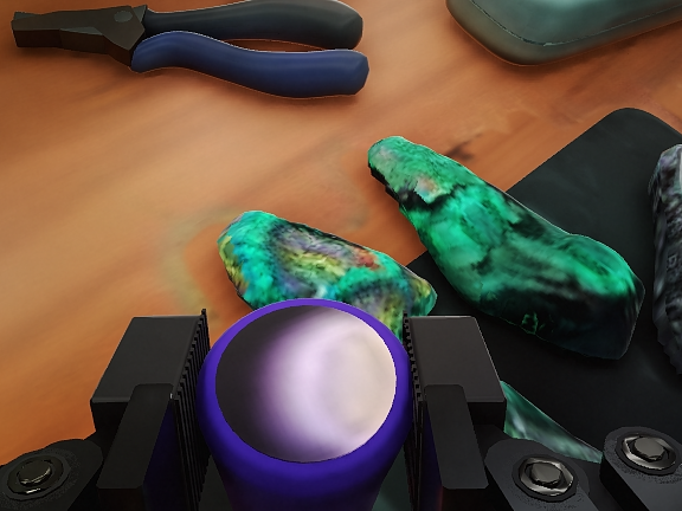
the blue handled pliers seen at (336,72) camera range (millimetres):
261
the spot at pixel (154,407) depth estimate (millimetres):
70
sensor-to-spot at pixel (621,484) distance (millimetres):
62
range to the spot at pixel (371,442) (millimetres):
74
